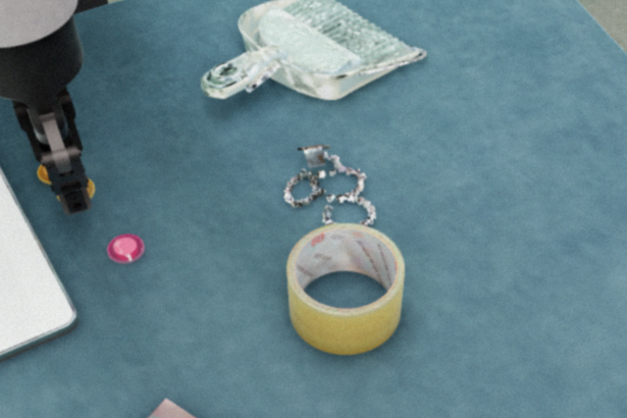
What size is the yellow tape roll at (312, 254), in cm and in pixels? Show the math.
True size ≈ 10.3 cm
Edge pixels: (345, 223), (345, 354)
Apparent size = 354 - 223 = 131 px
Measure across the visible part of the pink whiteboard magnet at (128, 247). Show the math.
True size ≈ 3.0 cm
Edge pixels: (108, 254), (143, 243)
Apparent size = sqrt((143 - 108)^2 + (254 - 243)^2) = 37 px
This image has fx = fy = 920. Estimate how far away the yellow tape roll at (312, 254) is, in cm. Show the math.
Depth = focal length * true size / apparent size = 920 * 10.3 / 131 = 72.3 cm
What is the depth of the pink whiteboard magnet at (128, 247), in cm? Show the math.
Depth = focal length * true size / apparent size = 920 * 3.0 / 37 = 74.6 cm
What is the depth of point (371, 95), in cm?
88.6
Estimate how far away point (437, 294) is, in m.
0.753
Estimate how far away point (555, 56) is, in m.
0.923
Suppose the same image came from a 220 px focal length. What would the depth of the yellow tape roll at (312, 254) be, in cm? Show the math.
Depth = focal length * true size / apparent size = 220 * 10.3 / 131 = 17.3 cm
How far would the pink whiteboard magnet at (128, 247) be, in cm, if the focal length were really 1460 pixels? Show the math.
Depth = focal length * true size / apparent size = 1460 * 3.0 / 37 = 118.4 cm
